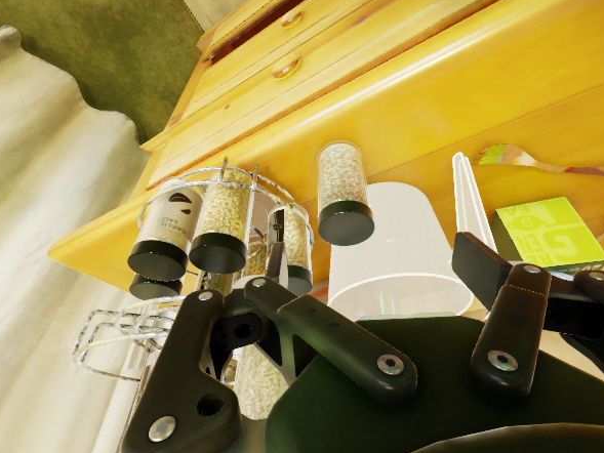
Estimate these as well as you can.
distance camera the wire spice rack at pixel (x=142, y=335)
Maybe 17.3 cm.

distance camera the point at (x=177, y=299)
Maybe 20.1 cm.

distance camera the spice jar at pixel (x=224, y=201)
Maybe 24.9 cm.

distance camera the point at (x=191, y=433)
Maybe 6.2 cm.

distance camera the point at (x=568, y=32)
Maybe 20.5 cm.

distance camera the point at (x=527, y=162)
Maybe 28.4 cm.

